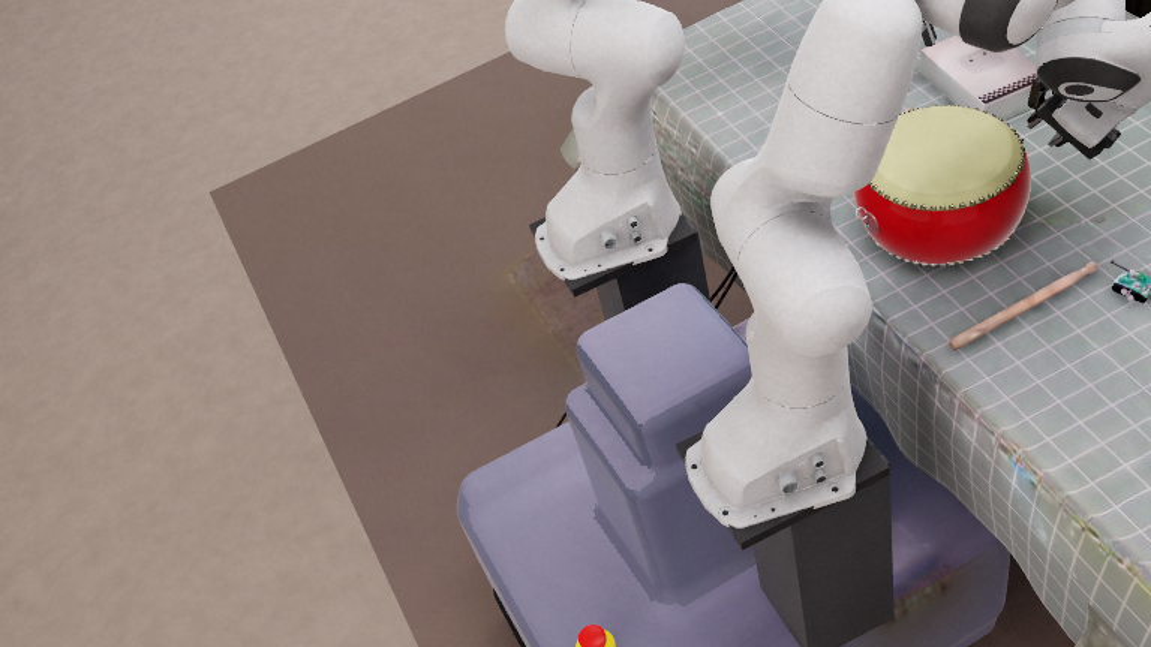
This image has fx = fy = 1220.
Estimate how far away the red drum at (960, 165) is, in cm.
165.5
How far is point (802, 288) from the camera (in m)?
1.177
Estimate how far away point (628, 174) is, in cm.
172.0
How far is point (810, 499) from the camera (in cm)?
144.9
